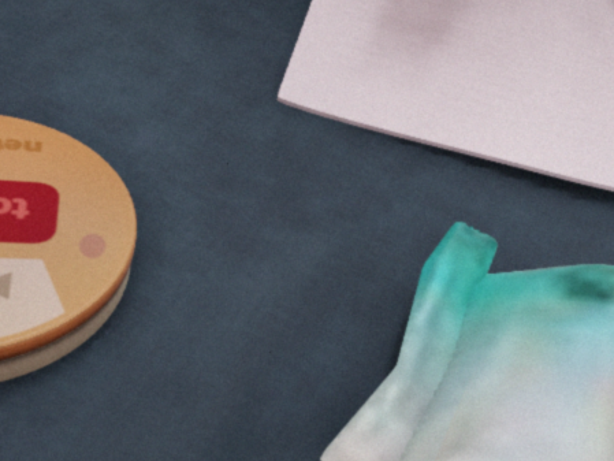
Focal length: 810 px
the round tin near column 21, row 266 depth estimate (millimeters)	195
the spot at column 23, row 256 depth estimate (millimeters)	197
the spot at column 559, row 52 depth estimate (millimeters)	351
the spot at column 44, row 364 depth estimate (millimeters)	193
the spot at column 534, row 385 depth estimate (millimeters)	170
the spot at column 108, row 266 depth estimate (millimeters)	200
Euclidean the round tin near column 21, row 266–the spot at column 22, row 229 (millimeters)	12
the spot at column 503, row 157 depth (from camera) (millimeters)	285
